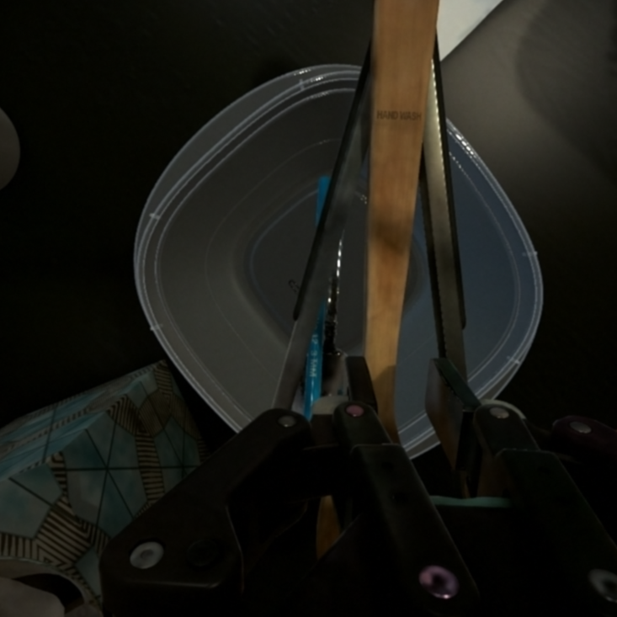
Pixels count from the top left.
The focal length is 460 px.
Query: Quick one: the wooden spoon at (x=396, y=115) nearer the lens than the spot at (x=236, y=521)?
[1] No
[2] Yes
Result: 1
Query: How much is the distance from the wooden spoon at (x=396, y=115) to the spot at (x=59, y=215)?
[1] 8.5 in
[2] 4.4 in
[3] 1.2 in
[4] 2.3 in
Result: 1
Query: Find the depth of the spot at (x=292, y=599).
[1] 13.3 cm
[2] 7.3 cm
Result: 2
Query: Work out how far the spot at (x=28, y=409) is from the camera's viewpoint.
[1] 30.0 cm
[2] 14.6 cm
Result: 1
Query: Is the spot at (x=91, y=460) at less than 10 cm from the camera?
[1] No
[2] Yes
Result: 1
